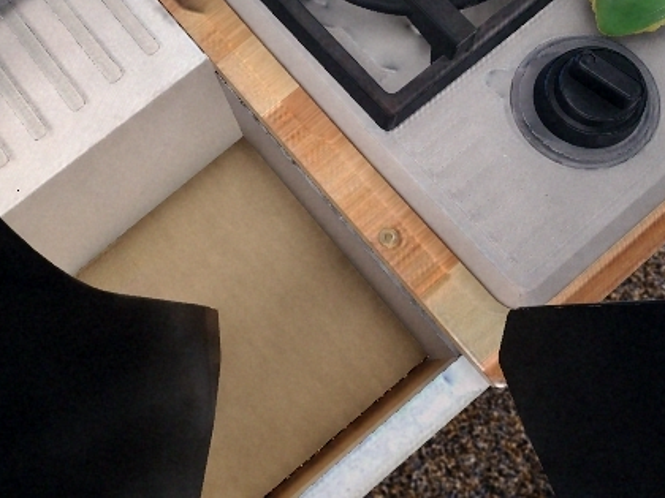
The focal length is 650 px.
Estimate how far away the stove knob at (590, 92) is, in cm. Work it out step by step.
Physical size ≈ 3.4 cm
Opposite edges: (590, 45), (590, 148)
Size in pixels = 148 - 45 = 103 px
Depth = focal length × physical size / size in pixels = 650 × 3.4 / 103 = 21.5 cm
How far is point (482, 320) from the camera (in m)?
0.22
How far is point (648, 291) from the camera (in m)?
0.72
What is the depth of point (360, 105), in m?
0.23
